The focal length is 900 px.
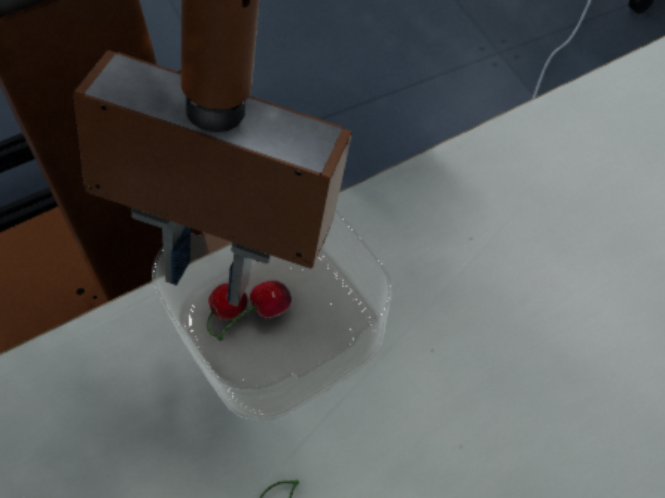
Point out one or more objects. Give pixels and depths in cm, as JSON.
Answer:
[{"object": "red cherry", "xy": [280, 296], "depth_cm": 71.9}]

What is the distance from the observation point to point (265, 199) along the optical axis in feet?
1.78

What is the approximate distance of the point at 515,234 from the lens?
0.77 meters

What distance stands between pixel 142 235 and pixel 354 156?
0.84m

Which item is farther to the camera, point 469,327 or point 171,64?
point 171,64

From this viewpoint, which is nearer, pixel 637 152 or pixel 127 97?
pixel 127 97

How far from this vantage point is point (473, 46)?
6.583 ft

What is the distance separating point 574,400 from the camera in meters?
0.68

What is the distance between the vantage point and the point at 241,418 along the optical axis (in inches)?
27.12

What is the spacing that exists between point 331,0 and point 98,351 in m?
1.55

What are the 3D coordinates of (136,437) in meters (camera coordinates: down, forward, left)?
(0.142, 0.684, 0.147)

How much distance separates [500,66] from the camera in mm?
1970

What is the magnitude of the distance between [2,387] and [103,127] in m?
0.28

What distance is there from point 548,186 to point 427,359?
0.21 meters

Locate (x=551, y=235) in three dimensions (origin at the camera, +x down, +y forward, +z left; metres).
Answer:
(-0.012, 0.770, -0.189)

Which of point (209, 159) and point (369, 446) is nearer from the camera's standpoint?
point (209, 159)

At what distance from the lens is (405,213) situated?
0.79 metres

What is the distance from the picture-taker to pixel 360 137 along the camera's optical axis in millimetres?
1869
